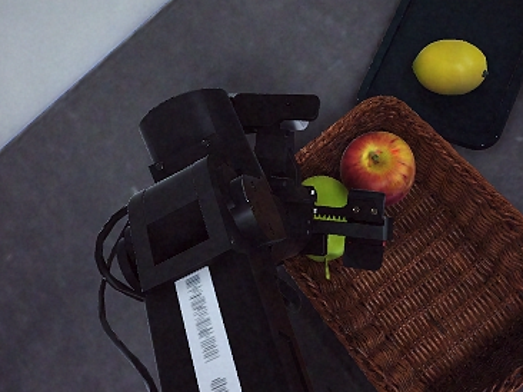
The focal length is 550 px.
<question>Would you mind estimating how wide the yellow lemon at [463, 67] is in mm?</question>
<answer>Approximately 74 millimeters.</answer>
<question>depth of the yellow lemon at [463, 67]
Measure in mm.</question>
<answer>Approximately 551 millimeters.</answer>
